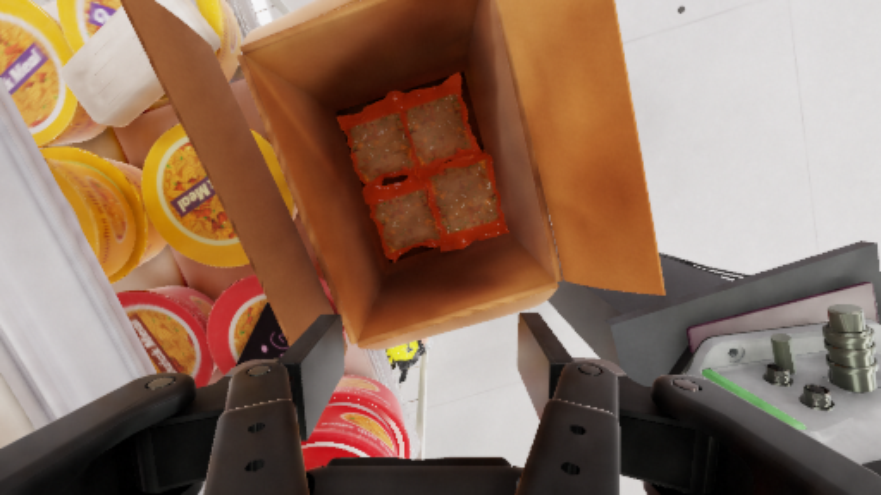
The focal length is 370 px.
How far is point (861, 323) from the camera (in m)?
0.254
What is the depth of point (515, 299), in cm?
37.7
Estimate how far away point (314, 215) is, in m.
0.385
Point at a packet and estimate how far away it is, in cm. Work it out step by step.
Position in the image: (441, 122)
Edges: (409, 133), (468, 115)
Apparent size = √((468 − 409)² + (133 − 115)²) = 62 px
Real size ≈ 11.0 cm
Distance = focal length × real size / apparent size = 370 × 11.0 / 62 = 65.6 cm
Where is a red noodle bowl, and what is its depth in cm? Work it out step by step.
Position in the image: (236, 318)
Edges: (211, 311), (252, 331)
Apparent size = √((252 − 211)² + (331 − 311)²) = 46 px
Real size ≈ 5.1 cm
Distance = focal length × real size / apparent size = 370 × 5.1 / 46 = 41.0 cm
